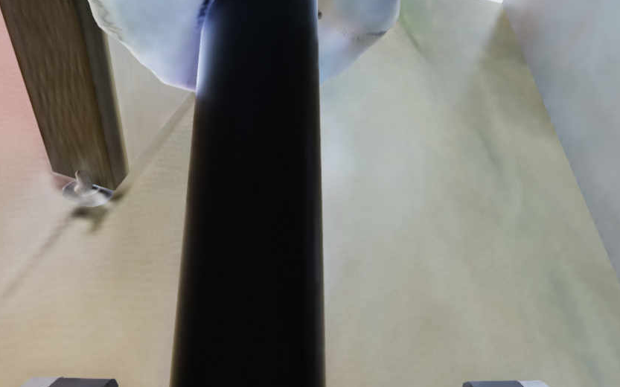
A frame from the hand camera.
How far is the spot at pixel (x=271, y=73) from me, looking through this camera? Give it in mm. The camera is 101 millimetres from the spot at pixel (x=271, y=73).
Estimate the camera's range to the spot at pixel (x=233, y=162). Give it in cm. Around 9 centimetres.
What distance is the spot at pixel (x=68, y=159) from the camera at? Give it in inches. Maybe 7 inches.
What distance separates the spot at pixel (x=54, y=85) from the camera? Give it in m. Estimated at 0.15 metres.
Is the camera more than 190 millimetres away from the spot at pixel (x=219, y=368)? no
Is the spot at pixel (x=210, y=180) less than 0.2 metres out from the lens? yes
